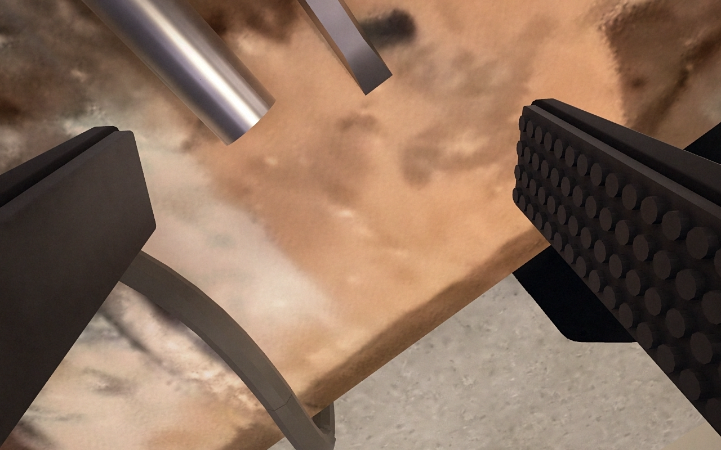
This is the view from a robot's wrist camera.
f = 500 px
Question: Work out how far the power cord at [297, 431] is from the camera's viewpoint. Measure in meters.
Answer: 0.166 m

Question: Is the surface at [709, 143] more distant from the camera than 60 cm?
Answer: yes

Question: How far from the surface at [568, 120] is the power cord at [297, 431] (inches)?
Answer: 5.2 in

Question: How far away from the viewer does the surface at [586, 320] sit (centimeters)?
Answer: 87.8 cm

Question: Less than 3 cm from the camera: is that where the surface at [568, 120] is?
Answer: no

